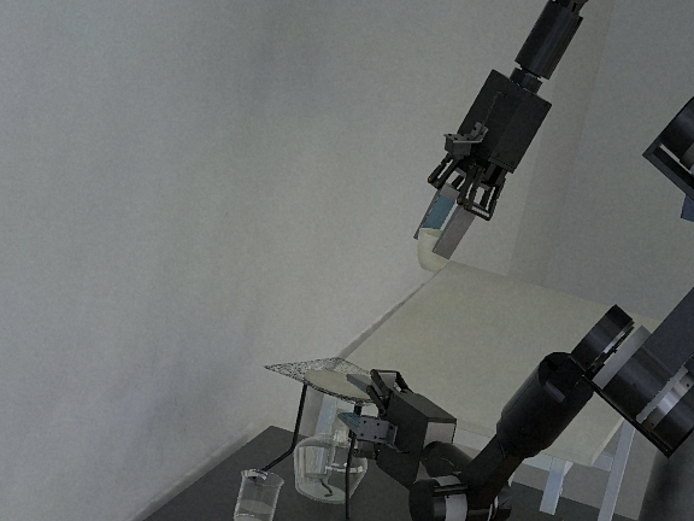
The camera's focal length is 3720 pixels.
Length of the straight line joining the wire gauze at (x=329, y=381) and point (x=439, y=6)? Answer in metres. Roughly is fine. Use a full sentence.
Point (x=439, y=6) lies at a distance from the wire gauze at (x=329, y=381) of about 0.8 meters.

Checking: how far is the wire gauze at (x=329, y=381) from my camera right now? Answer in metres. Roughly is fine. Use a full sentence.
Seen from the camera, the wire gauze at (x=329, y=381) lies at a depth of 4.6 meters.

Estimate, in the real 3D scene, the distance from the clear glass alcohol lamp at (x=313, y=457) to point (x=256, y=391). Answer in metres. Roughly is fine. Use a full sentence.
A straight line from the clear glass alcohol lamp at (x=313, y=457) to point (x=256, y=391) would be 0.3 meters long.

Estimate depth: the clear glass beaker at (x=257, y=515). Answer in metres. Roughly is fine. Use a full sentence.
The distance between the lens and the clear glass beaker at (x=257, y=515) is 4.4 meters.

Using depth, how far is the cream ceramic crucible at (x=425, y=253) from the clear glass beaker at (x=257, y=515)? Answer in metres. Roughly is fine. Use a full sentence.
In the real scene, the cream ceramic crucible at (x=425, y=253) and the clear glass beaker at (x=257, y=515) are separated by 0.4 meters, point to point.

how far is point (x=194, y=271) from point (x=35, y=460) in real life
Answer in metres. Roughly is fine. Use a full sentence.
In the real scene, point (x=35, y=460) and point (x=194, y=271) are separated by 0.5 meters, point to point.

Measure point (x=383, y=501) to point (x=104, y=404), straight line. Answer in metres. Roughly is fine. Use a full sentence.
The 3D distance between point (x=383, y=501) and point (x=104, y=404) comes to 0.6 meters.

